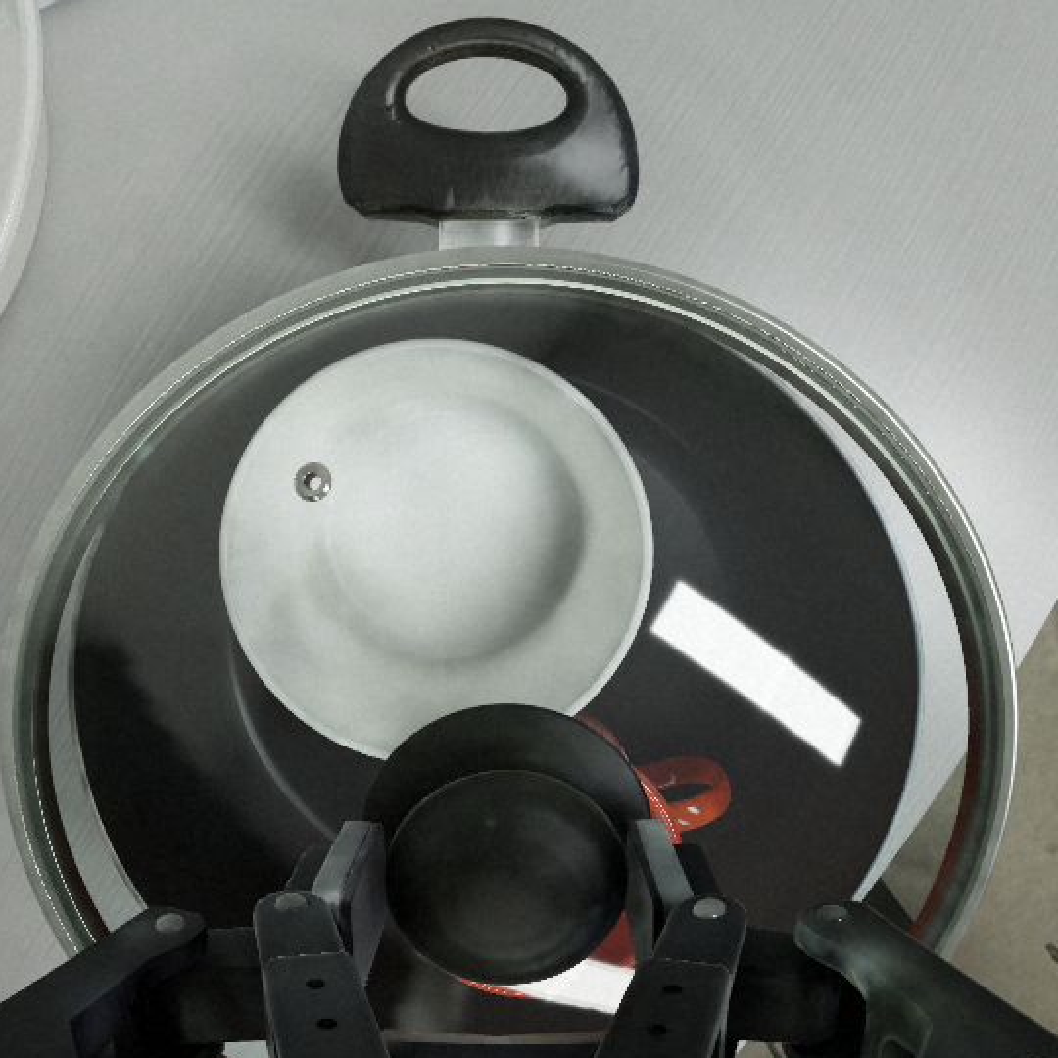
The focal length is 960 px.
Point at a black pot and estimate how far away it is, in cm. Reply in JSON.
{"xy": [563, 165], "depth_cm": 24.8}
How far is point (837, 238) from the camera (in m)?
0.357
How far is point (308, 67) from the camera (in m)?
0.354
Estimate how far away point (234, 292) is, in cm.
35.0
